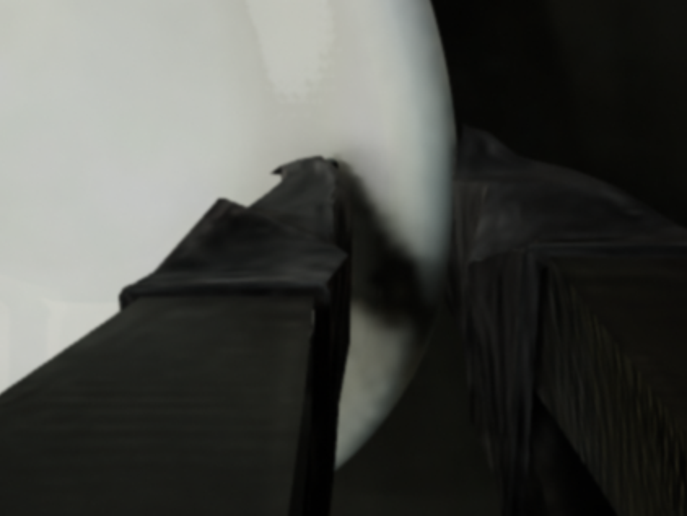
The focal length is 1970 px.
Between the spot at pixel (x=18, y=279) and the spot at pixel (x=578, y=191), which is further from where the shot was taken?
The spot at pixel (x=18, y=279).
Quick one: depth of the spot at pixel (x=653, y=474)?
9.9 centimeters.
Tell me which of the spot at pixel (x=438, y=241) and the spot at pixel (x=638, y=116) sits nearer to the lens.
The spot at pixel (x=438, y=241).
